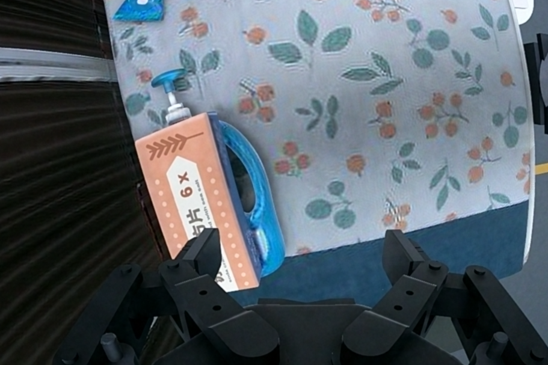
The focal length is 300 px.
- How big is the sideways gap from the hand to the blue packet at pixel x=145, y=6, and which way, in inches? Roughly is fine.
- Left: 8 in
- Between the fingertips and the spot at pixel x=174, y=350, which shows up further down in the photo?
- The spot at pixel x=174, y=350
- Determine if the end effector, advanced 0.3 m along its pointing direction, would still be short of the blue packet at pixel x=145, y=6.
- No
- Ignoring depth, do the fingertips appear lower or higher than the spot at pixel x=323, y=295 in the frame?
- Higher
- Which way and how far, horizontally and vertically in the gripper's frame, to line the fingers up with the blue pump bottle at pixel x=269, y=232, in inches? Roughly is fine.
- Left: 1 in / down: 3 in
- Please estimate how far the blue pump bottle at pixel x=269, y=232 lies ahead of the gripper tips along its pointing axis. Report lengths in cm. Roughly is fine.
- 20 cm
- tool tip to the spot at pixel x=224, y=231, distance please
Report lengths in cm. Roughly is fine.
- 19 cm
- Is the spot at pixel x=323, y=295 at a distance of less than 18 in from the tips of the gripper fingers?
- Yes
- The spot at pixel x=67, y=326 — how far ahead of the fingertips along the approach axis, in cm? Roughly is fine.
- 12 cm
